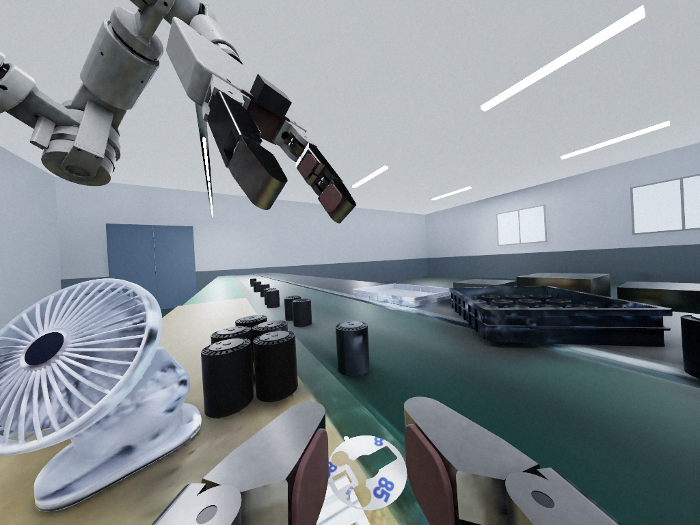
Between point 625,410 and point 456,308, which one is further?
point 456,308

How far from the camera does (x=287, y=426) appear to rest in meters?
0.10

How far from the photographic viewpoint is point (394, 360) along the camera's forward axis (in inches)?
16.80

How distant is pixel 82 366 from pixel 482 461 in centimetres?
29.0

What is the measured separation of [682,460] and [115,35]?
911mm

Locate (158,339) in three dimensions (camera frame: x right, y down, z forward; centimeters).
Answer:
(-18.9, 7.6, 21.1)

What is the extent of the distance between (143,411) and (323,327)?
484 mm

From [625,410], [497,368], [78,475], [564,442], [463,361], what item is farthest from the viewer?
[463,361]

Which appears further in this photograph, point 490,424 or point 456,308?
point 456,308

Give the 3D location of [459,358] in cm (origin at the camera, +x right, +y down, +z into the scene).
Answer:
(21.6, 18.9, 42.0)

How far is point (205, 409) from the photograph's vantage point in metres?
0.28

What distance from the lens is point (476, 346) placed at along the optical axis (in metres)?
0.47

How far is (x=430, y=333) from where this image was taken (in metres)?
0.56

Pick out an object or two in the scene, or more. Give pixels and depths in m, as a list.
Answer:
- round white label [389, 482]: 0.103 m
- black crate [647, 329]: 0.395 m
- white desk fan [119, 370]: 0.193 m
- white tray [418, 292]: 1.146 m
- black cylinder [305, 310]: 0.691 m

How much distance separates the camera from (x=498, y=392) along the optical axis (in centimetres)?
31.1

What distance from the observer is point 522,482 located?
2.61 inches

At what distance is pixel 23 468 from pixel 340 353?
358mm

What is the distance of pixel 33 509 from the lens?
177mm
